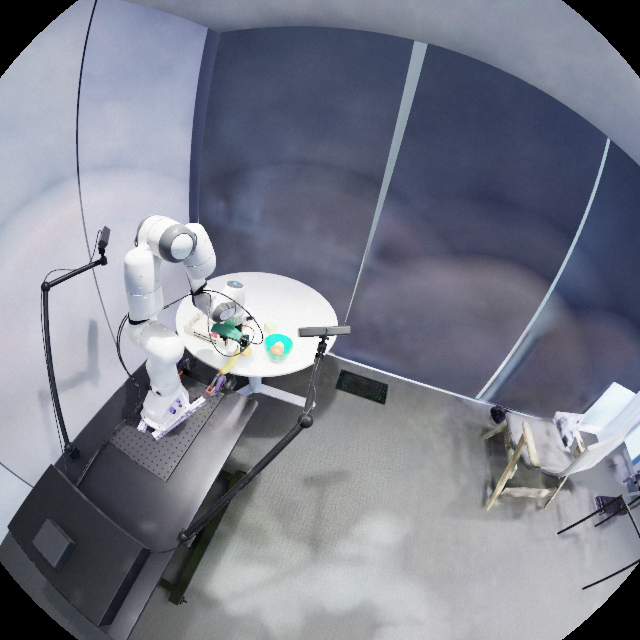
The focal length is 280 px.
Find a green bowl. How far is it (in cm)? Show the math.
Position in the image: (286, 341)
Endpoints: (264, 347), (293, 347)
Size in the image = 293 - 264 = 29 px
Actual size ≈ 14.9 cm
Distance = focal length × actual size / size in the image = 280 × 14.9 / 29 = 143.9 cm
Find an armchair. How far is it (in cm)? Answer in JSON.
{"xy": [531, 452], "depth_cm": 132.1}
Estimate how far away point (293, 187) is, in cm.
180.4
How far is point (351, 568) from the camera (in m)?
1.135
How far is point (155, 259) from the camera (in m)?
0.642
